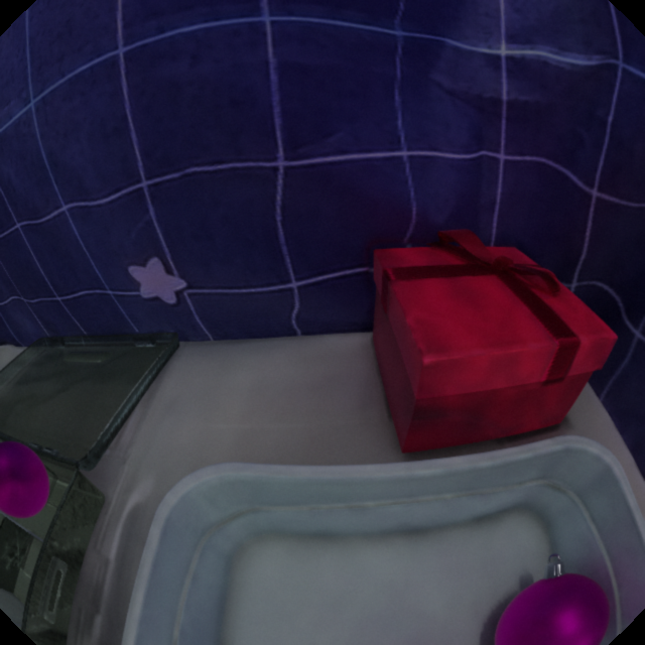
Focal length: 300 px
how much farther is the red gift box near (516,302) compared to the surface at (250,636)
Answer: 7.3 centimeters.
Tell me the distance from the viewpoint to the surface at (391,640).
Answer: 8.5 centimeters.
Tell me the distance between the camera and the surface at (145,608).
Answer: 6.0 centimeters.
Who's closer to the camera, the surface at (488,423) or the surface at (255,487)?
Answer: The surface at (255,487).
What depth does the camera see the surface at (445,475) at?
Answer: 11.0 centimeters.
Let me know the depth of the surface at (621,453).
Answer: 13.7 centimeters.
